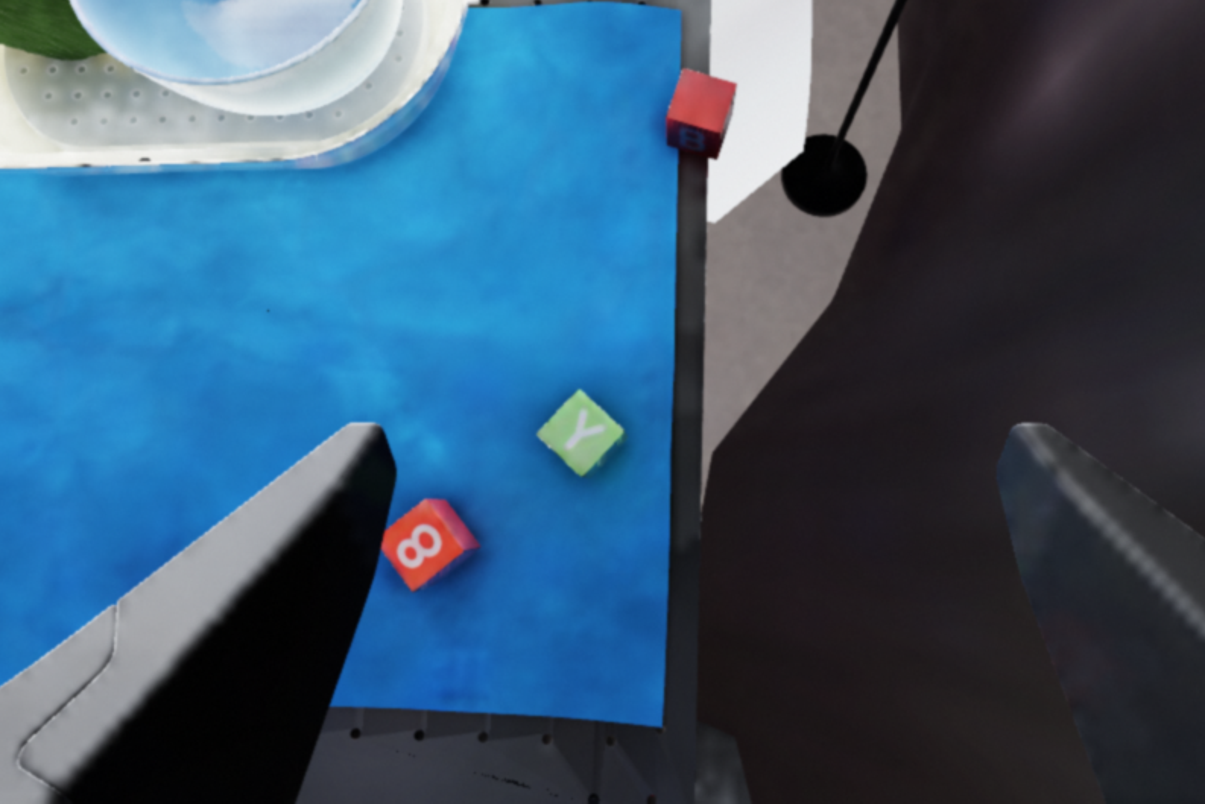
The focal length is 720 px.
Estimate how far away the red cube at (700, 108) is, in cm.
36.9
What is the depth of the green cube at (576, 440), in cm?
32.6
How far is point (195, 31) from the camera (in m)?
0.378
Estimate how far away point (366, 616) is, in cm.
34.7
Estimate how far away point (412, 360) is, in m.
0.371
